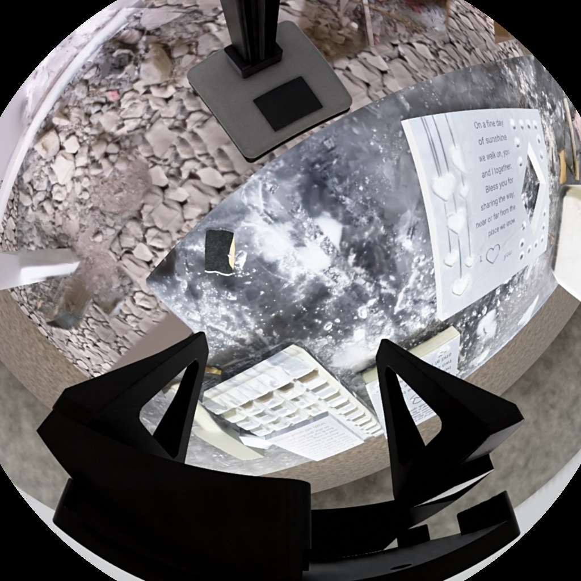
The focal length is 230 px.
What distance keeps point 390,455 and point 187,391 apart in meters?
0.098

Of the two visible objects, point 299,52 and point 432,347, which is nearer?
point 432,347

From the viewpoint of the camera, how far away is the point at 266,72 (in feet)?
1.838

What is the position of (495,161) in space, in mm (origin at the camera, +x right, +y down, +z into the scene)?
(236, -148, 164)

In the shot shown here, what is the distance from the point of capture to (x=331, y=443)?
0.354 m

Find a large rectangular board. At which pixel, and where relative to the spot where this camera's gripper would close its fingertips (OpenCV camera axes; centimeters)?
(486, 192), offset (22.2, -14.0, 6.8)

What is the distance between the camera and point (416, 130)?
153 millimetres

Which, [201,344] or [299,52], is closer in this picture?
[201,344]

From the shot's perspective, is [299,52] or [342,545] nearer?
[342,545]

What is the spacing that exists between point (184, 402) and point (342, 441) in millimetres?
376

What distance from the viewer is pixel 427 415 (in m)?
0.376

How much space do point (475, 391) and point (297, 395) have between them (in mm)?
245

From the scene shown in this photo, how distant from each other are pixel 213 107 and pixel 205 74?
0.493ft

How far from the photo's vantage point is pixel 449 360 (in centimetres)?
29.1

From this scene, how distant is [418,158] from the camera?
0.169 metres

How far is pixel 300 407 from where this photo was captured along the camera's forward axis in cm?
28.5

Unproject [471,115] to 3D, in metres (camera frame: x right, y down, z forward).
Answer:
(0.189, -0.183, 0.141)

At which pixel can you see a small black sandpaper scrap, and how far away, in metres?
(213, 264), 0.208 metres

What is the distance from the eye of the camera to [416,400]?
333mm
